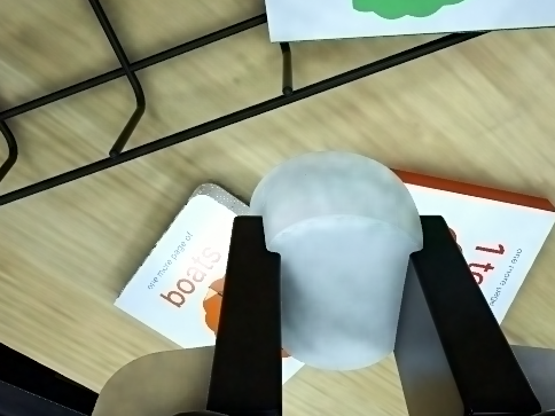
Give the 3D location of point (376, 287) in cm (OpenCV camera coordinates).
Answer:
(1.4, 1.1, 7.6)

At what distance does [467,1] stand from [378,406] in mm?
258

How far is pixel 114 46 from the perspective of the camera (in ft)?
0.71

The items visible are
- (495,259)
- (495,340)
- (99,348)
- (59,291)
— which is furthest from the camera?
(99,348)

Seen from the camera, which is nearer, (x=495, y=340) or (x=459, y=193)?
(x=495, y=340)

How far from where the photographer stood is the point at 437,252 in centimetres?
7.2

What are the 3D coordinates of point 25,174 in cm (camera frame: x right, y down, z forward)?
(-12.1, -1.6, 25.4)

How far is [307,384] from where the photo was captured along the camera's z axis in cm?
32.4

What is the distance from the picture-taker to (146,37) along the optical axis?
0.721 ft

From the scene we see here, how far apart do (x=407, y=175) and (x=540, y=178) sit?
66 mm

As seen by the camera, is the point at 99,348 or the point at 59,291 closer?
the point at 59,291

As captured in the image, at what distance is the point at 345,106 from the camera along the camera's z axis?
0.768ft

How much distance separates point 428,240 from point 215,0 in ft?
0.56

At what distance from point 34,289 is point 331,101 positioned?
190 mm

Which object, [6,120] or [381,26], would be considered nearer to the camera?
[381,26]

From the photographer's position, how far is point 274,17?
0.19m

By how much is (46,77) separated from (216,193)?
3.54 inches

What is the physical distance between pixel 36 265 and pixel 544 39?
0.27 meters

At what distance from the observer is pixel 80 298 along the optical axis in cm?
29.2

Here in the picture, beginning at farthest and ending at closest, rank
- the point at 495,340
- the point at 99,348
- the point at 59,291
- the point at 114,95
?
the point at 99,348, the point at 59,291, the point at 114,95, the point at 495,340

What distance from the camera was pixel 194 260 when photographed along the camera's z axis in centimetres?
25.6

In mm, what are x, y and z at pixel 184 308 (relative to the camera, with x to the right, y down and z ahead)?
(-48, 51, 272)

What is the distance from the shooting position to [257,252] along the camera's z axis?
0.07 metres
